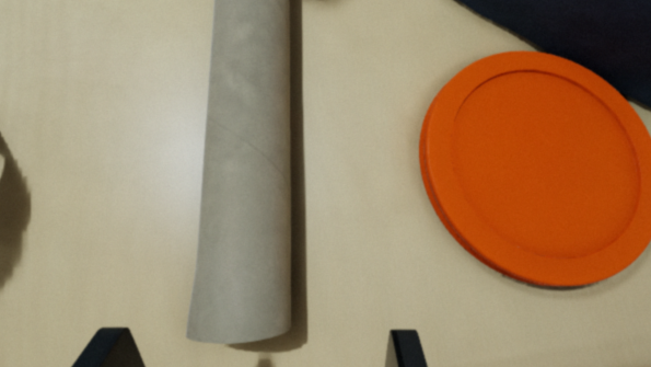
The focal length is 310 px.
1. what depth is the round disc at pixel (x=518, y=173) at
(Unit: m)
Roughly 0.194 metres.
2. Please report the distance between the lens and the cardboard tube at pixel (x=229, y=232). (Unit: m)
Roughly 0.138 metres.
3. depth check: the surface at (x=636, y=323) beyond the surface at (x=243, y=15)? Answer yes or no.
Yes.
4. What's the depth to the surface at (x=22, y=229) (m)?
Roughly 0.174 metres.
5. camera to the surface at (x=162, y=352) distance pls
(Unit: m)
Roughly 0.165 metres.
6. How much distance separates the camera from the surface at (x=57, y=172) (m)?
Roughly 0.183 metres.
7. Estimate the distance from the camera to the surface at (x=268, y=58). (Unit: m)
Roughly 0.163 metres.
